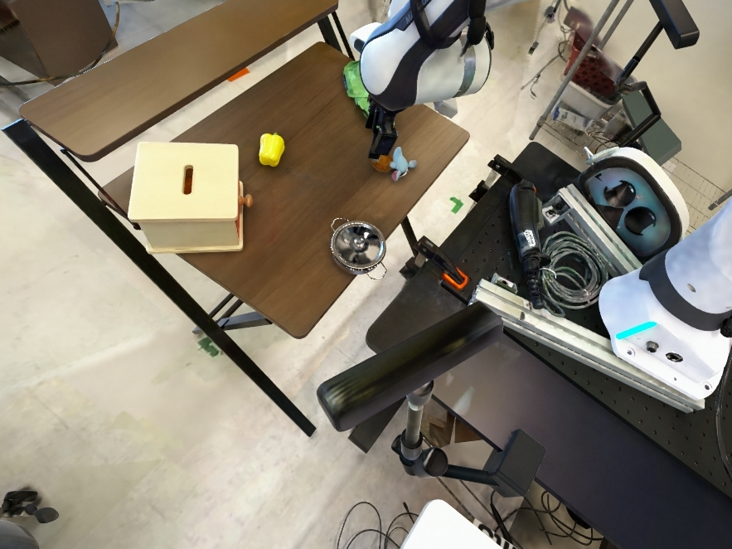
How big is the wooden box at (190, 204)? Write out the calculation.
Actual size ≈ 18.3 cm
Edge pixels: (190, 142), (190, 252)
Size in pixels = 252 − 142 = 110 px
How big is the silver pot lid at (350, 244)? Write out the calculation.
Actual size ≈ 9.6 cm
Edge pixels: (331, 244), (385, 244)
Size in pixels = 385 − 331 = 54 px
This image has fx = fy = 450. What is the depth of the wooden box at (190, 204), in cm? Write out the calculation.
Distance from the camera = focal length × actual size ÷ size in pixels = 450 × 18.3 ÷ 110 = 74.9 cm
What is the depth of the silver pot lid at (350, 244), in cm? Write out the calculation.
Distance from the camera = focal length × actual size ÷ size in pixels = 450 × 9.6 ÷ 54 = 80.0 cm
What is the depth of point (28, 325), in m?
1.270
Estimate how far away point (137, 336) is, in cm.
132.1
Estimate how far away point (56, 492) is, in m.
1.101
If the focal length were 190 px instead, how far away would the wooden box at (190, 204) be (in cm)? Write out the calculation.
Distance from the camera = focal length × actual size ÷ size in pixels = 190 × 18.3 ÷ 110 = 31.6 cm
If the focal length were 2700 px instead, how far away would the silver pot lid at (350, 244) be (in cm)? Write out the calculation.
Distance from the camera = focal length × actual size ÷ size in pixels = 2700 × 9.6 ÷ 54 = 480.0 cm
